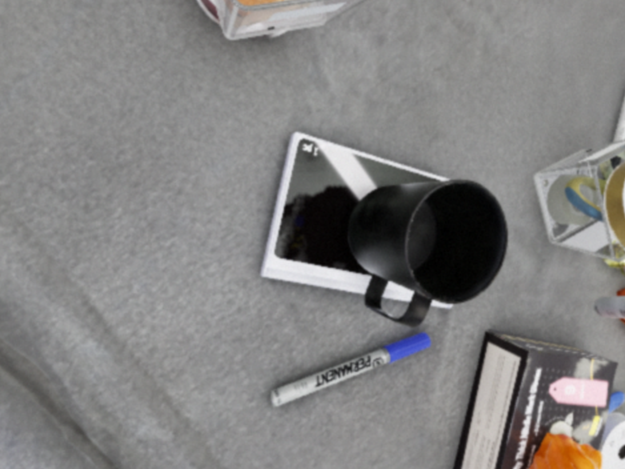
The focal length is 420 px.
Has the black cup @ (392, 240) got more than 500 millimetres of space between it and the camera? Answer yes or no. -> No.
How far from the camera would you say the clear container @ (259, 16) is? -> Approximately 255 millimetres.
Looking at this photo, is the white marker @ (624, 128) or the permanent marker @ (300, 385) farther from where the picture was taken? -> The white marker.
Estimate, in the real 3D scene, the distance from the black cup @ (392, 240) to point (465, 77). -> Approximately 227 millimetres.
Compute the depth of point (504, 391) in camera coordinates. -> Approximately 408 millimetres.
